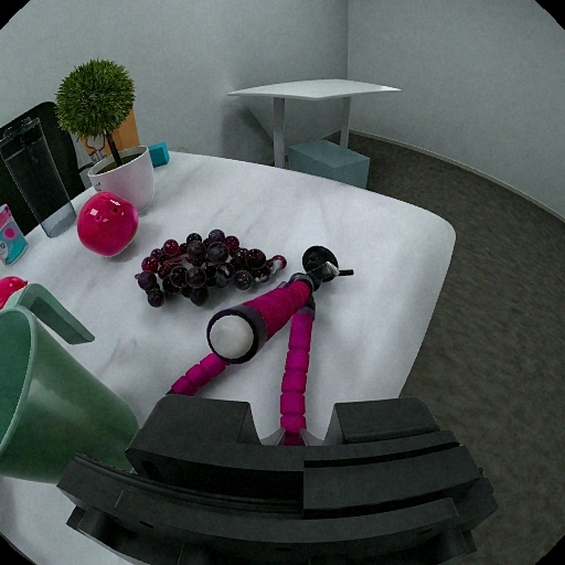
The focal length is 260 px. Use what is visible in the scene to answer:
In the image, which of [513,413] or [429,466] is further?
[513,413]

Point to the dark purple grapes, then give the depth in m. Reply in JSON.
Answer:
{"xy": [193, 249], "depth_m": 0.214}

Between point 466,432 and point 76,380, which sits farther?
point 466,432

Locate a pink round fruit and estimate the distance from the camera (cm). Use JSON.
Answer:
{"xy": [104, 227], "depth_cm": 23.1}

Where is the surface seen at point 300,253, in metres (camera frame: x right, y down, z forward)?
(0.018, -0.030, 0.262)

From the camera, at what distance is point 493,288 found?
3.631 ft

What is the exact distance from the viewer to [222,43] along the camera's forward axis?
1.07m

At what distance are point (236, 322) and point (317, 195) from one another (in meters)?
0.31

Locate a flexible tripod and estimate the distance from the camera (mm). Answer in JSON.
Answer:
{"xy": [232, 336], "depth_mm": 61}

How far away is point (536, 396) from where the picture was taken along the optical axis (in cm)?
68.5

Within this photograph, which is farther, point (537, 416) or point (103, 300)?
point (537, 416)

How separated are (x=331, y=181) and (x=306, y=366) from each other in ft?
0.98

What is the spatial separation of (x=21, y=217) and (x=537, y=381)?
2.28m

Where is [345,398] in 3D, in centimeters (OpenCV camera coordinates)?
(4.5, 8.2, 16.7)

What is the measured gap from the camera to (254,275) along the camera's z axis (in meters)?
0.23

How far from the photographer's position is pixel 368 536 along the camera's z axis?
20mm

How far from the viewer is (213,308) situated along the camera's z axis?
8.68 inches

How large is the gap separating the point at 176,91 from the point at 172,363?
1486 millimetres

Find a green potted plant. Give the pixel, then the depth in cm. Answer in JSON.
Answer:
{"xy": [107, 104], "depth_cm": 21.7}

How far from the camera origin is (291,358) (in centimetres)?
16.3

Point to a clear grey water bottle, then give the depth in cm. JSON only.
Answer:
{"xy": [38, 183], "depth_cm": 25.7}

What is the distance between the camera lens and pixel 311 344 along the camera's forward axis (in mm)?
194
